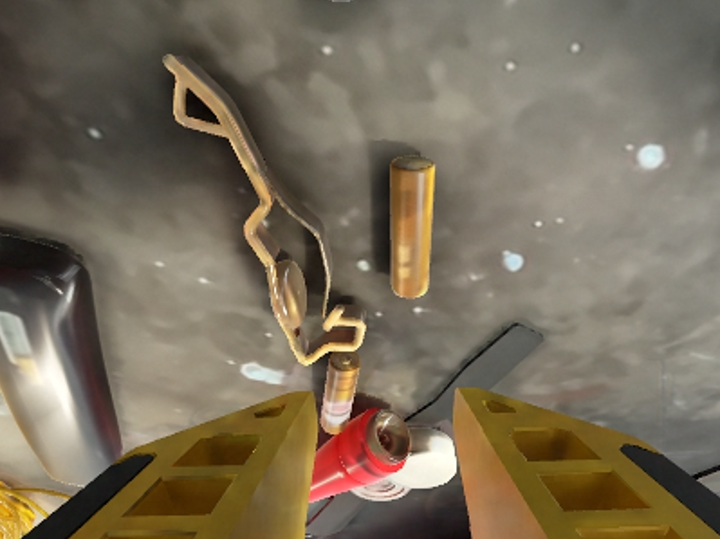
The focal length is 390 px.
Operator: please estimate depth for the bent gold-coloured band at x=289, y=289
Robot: about 5.4 in
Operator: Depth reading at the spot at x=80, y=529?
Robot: about 1.9 in
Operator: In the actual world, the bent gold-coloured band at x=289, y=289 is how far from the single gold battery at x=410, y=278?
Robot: about 1.7 in
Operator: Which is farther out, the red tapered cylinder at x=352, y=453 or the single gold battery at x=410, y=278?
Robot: the red tapered cylinder
